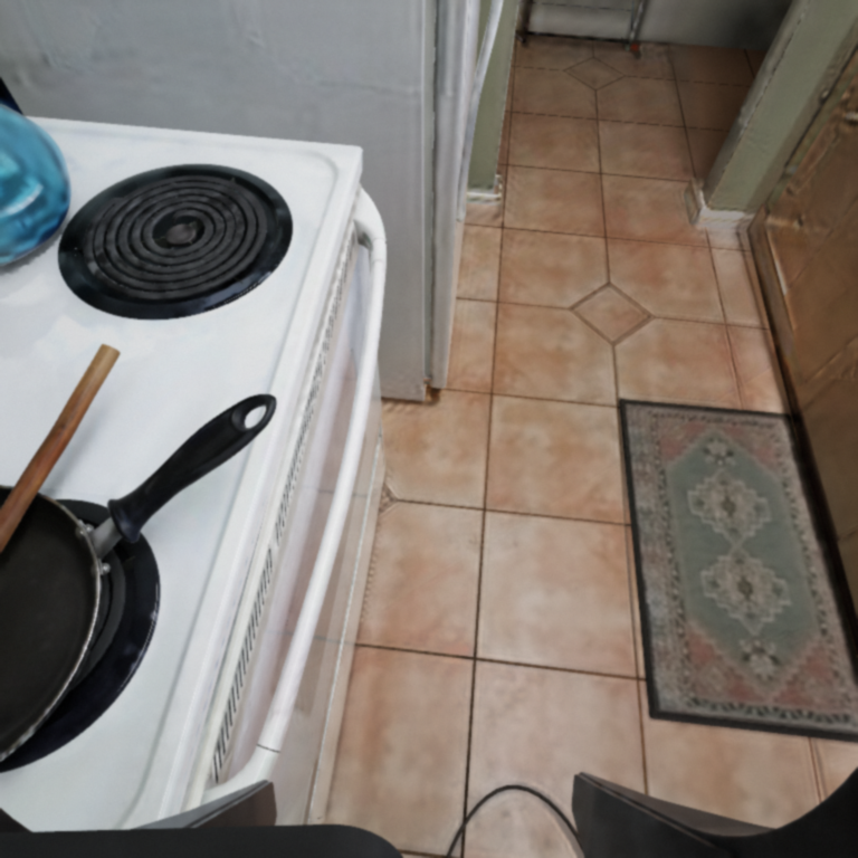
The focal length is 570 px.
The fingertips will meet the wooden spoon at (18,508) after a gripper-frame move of 11.1 inches left, 2.0 inches down and 10.5 inches forward.
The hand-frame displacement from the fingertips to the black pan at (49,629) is 10.2 inches left, 5.1 inches down and 9.3 inches forward.
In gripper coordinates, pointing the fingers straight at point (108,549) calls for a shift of 8.6 inches left and 3.0 inches down.
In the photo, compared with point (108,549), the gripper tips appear lower.
